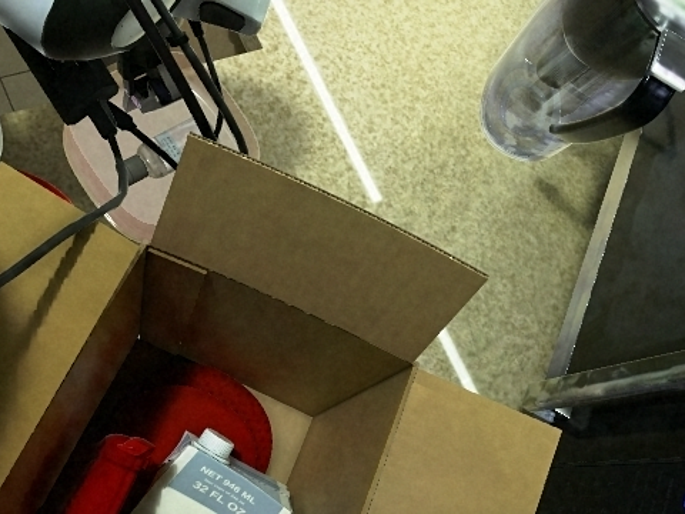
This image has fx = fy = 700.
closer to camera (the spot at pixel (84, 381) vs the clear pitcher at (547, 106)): The spot at pixel (84, 381).
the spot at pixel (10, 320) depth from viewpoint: 33.4cm.
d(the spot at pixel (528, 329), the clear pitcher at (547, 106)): 22.3cm.
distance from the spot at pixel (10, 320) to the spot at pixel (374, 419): 21.3cm.
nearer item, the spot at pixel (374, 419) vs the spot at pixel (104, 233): The spot at pixel (104, 233).
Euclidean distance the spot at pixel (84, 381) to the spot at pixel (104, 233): 10.7cm.
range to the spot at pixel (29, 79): 150.5cm.
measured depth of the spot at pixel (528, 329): 72.9cm.
